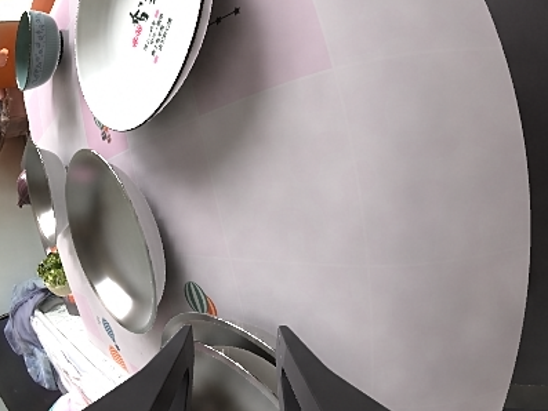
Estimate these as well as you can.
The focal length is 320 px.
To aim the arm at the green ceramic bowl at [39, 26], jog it 22.9 cm to the left and 18.5 cm up.
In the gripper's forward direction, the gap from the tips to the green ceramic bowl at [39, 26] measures 25.9 cm.
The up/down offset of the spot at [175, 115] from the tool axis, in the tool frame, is 6.6 cm up.
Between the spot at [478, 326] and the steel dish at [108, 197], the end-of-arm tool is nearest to the spot at [478, 326].
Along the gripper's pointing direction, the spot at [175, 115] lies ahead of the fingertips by 14.1 cm.
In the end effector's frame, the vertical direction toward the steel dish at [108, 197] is down.
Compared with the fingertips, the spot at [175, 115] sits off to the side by 4.1 cm to the left.
